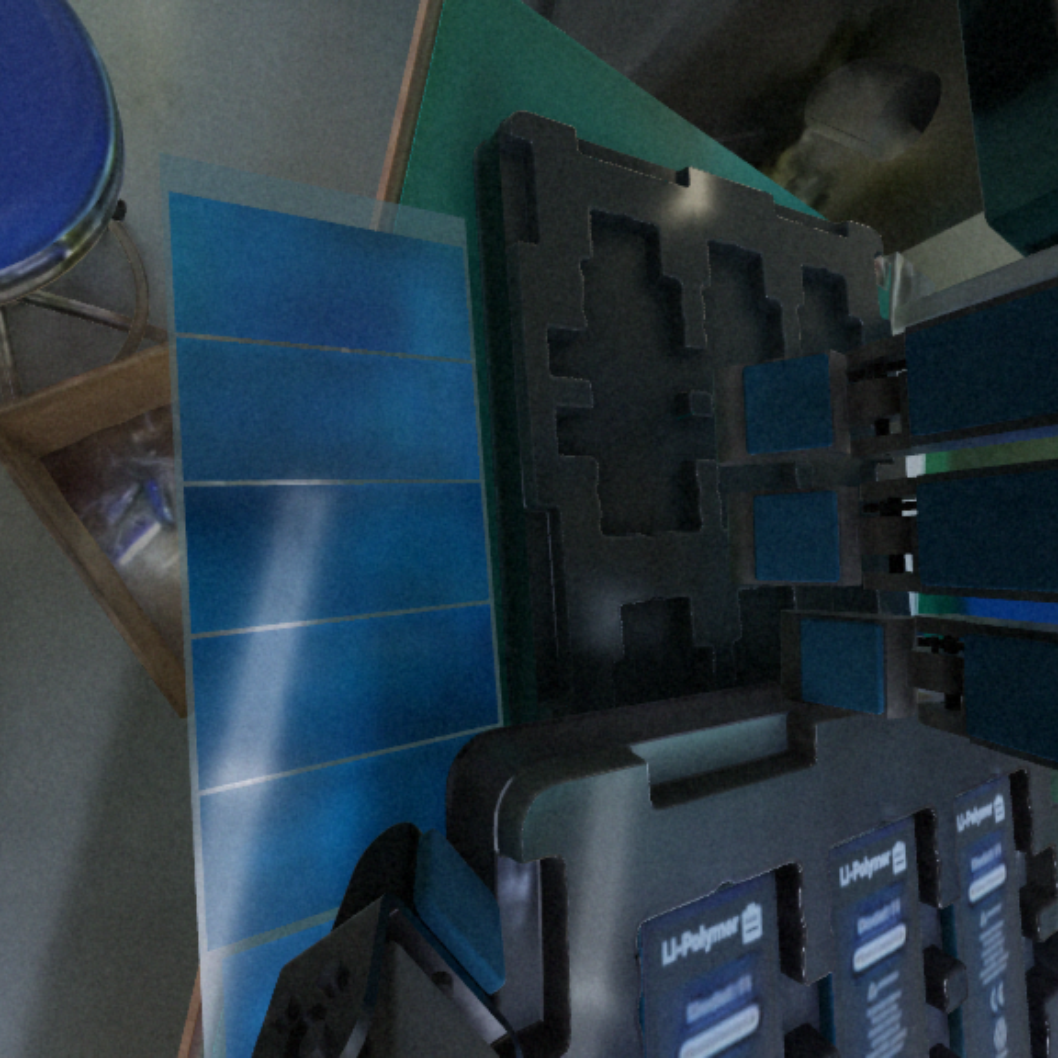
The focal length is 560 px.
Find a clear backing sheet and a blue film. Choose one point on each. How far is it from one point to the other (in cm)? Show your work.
Clear backing sheet: at (230, 190), depth ~ 17.5 cm
Blue film: at (348, 665), depth ~ 17.9 cm
Offset across the image ~ 15.3 cm
Depth offset = 17.9 - 17.5 = 0.4 cm
Straight-line distance = sqrt(offset across the image**2 + depth offset**2) = sqrt(15.3**2 + 0.4**2) = 15.3 cm
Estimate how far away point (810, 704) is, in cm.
15.0
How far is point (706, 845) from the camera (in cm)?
12.2
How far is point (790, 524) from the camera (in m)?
0.14
